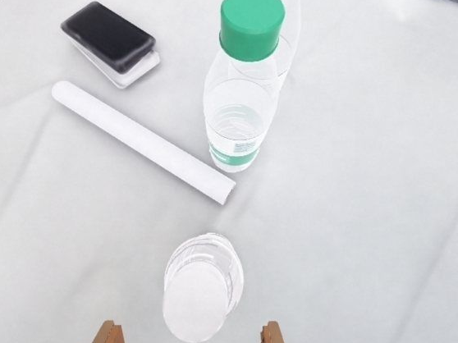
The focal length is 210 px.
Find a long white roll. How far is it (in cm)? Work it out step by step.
Pixel: (132, 134)
Edge pixels: (135, 150), (148, 129)
Apparent size = sqrt((148 - 135)**2 + (150 - 129)**2) = 25 px
Actual size ~ 3.3 cm
Distance = focal length * actual size / apparent size = 210 * 3.3 / 25 = 27.7 cm
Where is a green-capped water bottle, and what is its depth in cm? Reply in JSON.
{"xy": [229, 102], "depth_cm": 14.8}
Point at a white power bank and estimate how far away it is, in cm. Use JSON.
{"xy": [150, 58], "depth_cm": 35.1}
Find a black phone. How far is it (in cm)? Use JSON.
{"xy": [116, 46], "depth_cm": 34.4}
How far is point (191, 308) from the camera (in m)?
0.11
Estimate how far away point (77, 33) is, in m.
0.35
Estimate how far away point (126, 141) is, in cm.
29.6
